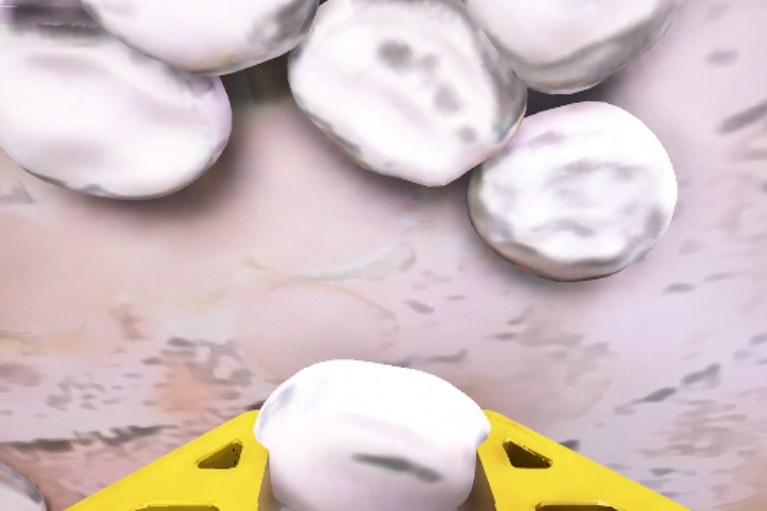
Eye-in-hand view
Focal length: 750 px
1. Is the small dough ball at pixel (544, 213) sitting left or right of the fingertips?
right
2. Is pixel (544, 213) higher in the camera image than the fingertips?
yes
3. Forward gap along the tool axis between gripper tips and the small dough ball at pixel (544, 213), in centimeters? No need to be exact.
2 cm
